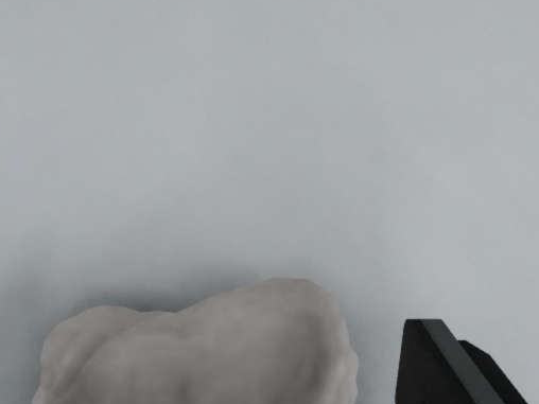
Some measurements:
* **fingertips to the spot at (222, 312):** 0.010 meters
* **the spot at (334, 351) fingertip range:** 0.038 meters
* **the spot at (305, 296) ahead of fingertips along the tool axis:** 0.008 meters
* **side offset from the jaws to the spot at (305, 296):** right: 0.028 meters
